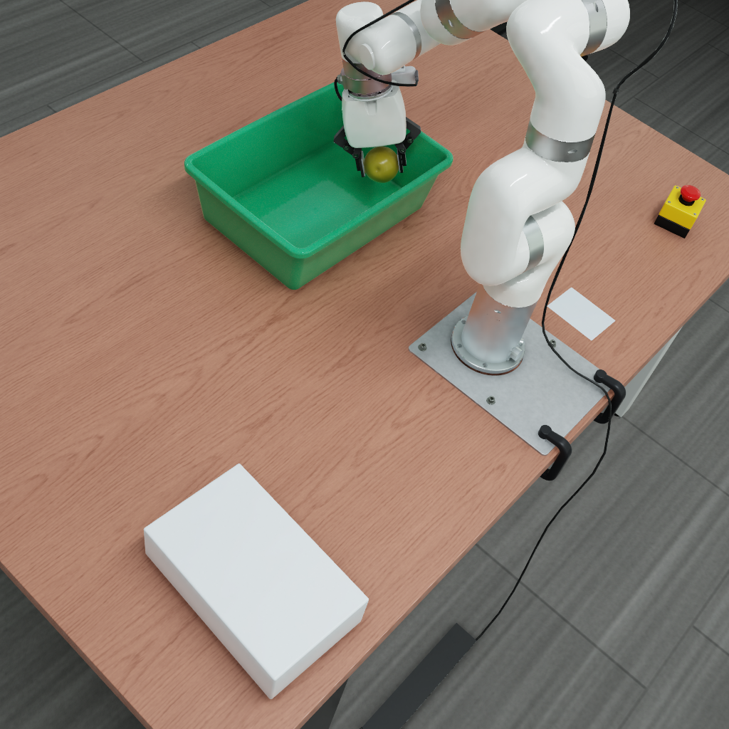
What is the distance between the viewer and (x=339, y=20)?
1.467 metres

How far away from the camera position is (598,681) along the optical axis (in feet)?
6.608

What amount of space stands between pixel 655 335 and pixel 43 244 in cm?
108.1

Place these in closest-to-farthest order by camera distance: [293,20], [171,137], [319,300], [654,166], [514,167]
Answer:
[514,167] < [319,300] < [171,137] < [654,166] < [293,20]

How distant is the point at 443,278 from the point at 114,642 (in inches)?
33.18

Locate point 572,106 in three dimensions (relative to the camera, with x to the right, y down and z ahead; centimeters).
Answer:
(26.1, -32.5, 115.9)

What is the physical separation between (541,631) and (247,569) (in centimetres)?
109.8

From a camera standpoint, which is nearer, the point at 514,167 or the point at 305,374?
the point at 514,167

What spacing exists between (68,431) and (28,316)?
234 millimetres

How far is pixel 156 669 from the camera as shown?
1157 mm

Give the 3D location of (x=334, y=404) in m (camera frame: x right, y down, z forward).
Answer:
(-0.048, 0.063, 1.450)

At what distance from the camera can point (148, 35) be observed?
10.573 ft

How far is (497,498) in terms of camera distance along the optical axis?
1.388 metres

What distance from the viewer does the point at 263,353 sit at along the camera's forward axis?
1.492m

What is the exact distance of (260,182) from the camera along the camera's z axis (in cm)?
173.6

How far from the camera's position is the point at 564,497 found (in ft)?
7.533

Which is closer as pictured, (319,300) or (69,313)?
(69,313)
